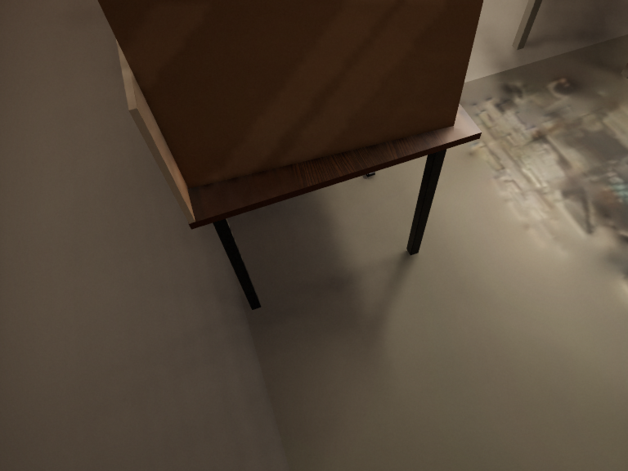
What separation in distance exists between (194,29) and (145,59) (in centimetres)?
11.8

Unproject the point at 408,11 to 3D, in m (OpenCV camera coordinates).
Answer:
(0.203, -0.481, 0.962)

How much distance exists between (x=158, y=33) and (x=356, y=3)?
0.402 m

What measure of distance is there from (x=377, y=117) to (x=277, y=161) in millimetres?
296

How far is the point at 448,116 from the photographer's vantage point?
4.167ft

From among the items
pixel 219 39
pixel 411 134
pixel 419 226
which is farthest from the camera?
pixel 419 226

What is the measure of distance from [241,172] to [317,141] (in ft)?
0.748

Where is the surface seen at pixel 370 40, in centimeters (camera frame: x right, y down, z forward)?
(12.5, -43.5, 99.7)

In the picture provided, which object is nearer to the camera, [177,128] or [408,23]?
[408,23]

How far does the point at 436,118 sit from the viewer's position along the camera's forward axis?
1.263 metres

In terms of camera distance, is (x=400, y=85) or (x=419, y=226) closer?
(x=400, y=85)

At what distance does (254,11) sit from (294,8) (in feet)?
0.264

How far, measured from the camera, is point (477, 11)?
39.62 inches

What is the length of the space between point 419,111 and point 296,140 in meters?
0.346

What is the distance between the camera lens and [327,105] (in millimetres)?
1121

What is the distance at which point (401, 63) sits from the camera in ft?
3.515

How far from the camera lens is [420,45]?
1043 mm

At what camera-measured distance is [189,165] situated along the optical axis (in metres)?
1.172

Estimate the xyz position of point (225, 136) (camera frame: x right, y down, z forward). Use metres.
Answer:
(-0.222, -0.249, 1.120)

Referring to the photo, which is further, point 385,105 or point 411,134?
point 411,134

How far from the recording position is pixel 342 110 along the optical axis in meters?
1.149

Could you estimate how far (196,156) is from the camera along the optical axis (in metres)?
1.152

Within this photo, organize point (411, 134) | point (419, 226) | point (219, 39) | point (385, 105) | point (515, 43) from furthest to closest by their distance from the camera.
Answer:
1. point (515, 43)
2. point (419, 226)
3. point (411, 134)
4. point (385, 105)
5. point (219, 39)
